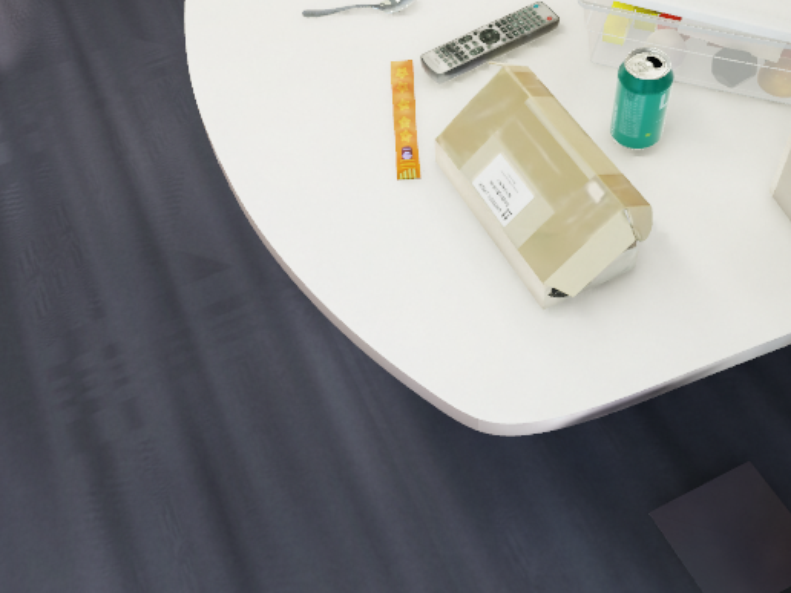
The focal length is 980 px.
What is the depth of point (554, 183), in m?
1.09
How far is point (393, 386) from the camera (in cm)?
191.7
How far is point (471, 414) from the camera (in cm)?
103.6
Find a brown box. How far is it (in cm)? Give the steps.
Pixel: (514, 143)
Edge pixels: (478, 93), (611, 278)
Apparent span = √((611 − 478)² + (278 − 93)²) = 228 px
Physical span ≈ 27.3 cm
Depth = focal length × physical span ÷ apparent span = 980 × 27.3 ÷ 228 = 117.3 cm
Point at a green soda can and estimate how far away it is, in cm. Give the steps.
Pixel: (644, 103)
Edge pixels: (631, 148), (651, 47)
Apparent span = √((651 − 631)² + (148 − 47)²) = 103 px
Physical span ≈ 12.5 cm
Depth = focal length × physical span ÷ apparent span = 980 × 12.5 ÷ 103 = 118.9 cm
